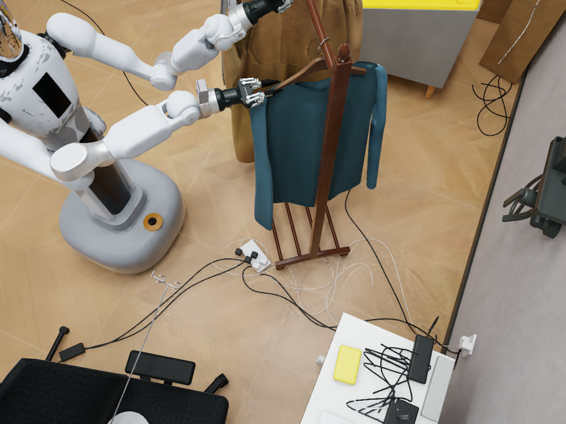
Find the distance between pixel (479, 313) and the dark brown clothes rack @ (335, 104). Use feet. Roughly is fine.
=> ~4 ft
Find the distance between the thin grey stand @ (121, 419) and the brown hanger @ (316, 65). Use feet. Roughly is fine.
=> ~5 ft
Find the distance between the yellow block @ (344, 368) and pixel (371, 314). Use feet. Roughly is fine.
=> ~3 ft
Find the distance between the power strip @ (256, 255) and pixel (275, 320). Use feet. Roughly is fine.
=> ~1 ft
